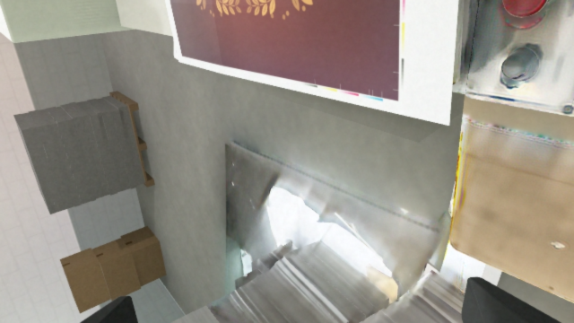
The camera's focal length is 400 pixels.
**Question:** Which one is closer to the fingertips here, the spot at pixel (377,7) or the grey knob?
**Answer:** The spot at pixel (377,7)

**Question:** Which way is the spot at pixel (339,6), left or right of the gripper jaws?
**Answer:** Right

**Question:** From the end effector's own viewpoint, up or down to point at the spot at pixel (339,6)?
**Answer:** Up

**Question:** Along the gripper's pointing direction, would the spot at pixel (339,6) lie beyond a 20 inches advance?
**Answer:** No

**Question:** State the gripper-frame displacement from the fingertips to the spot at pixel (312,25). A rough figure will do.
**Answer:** Right 1 inch / up 1 inch / forward 14 inches

